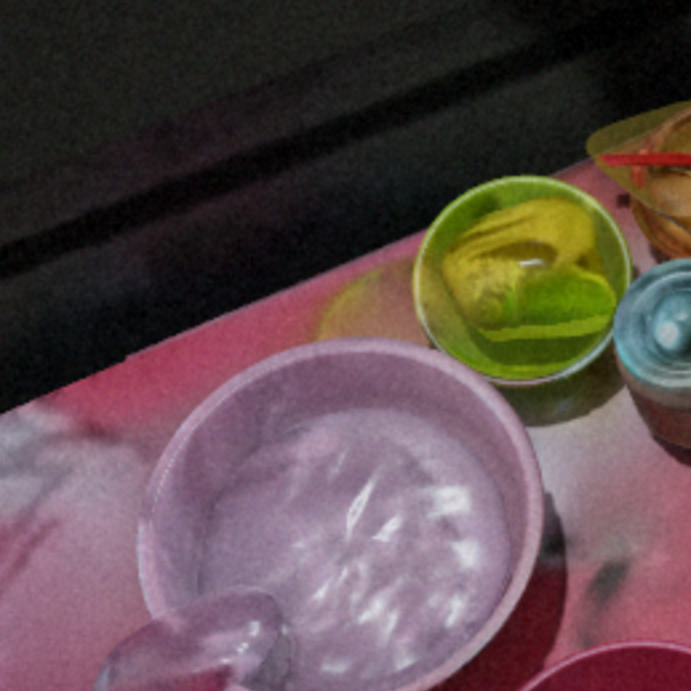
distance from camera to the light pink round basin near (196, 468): 302 centimeters
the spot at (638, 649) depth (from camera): 286 centimeters
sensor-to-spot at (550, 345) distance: 305 centimeters
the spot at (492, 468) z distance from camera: 301 centimeters
